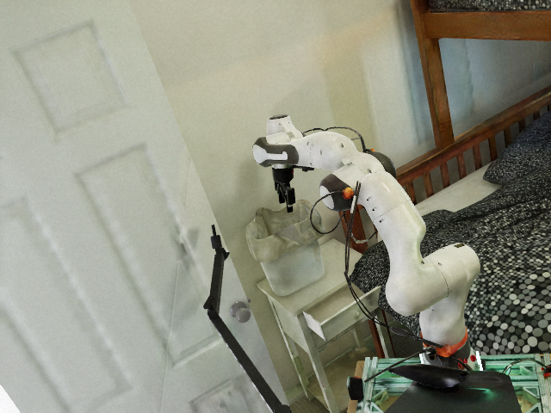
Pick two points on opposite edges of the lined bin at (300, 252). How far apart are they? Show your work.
Real span ≈ 32.4 cm
Edge pixels: (273, 210), (306, 285)
Apparent span = √((306 − 273)² + (285 − 210)²) = 82 px
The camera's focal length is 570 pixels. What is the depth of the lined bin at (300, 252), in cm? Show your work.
Depth = focal length × real span ÷ apparent span = 570 × 32.4 ÷ 82 = 225.2 cm
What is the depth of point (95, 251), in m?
1.70
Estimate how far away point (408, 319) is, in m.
2.08
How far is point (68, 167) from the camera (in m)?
1.59
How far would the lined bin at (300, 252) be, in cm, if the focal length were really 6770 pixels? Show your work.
Depth = focal length × real span ÷ apparent span = 6770 × 32.4 ÷ 82 = 2675.0 cm
